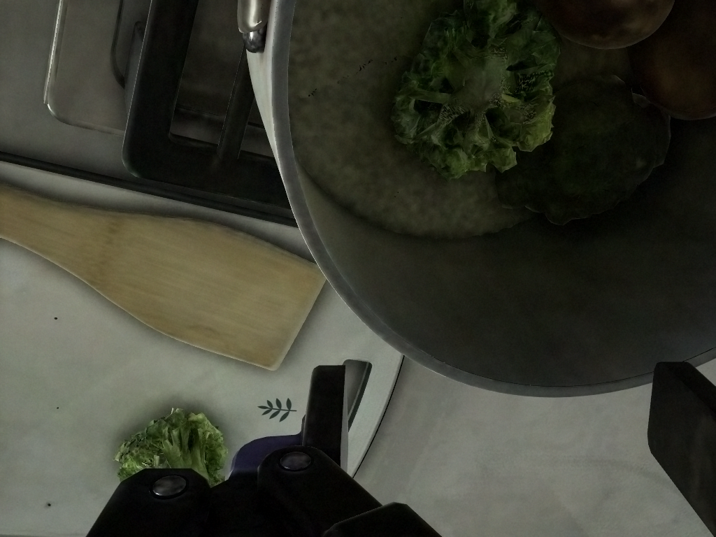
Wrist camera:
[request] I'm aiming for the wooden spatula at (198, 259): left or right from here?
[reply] left
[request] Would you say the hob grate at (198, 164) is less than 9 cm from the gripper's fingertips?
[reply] no
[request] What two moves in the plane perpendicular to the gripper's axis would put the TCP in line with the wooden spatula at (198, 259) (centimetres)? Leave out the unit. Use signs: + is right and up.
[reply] (-10.2, -2.1)
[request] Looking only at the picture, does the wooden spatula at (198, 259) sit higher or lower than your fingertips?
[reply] higher
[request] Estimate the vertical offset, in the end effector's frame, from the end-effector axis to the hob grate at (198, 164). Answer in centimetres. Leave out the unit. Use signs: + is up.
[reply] +2.9
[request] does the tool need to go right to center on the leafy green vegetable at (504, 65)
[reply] yes
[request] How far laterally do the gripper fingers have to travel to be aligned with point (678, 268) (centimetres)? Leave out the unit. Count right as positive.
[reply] +8.7
